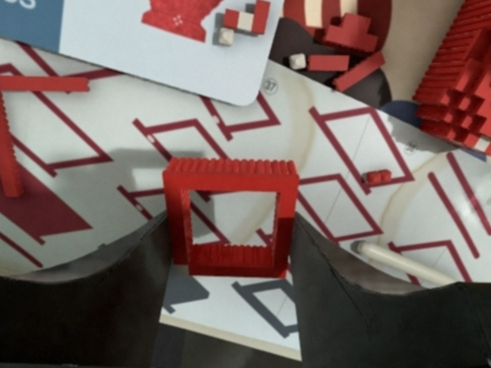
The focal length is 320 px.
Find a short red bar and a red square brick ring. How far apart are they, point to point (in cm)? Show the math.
Short red bar: at (357, 73), depth ≈ 17.7 cm
Red square brick ring: at (275, 262), depth ≈ 15.3 cm
Gap across the image ≈ 11.3 cm
Depth gap = 17.7 − 15.3 = 2.4 cm
Total distance = √(gap across the image² + depth gap²) = √(11.3² + 2.4²) = 11.6 cm
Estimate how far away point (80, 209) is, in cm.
20.6
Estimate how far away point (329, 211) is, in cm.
21.7
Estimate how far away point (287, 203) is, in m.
0.134
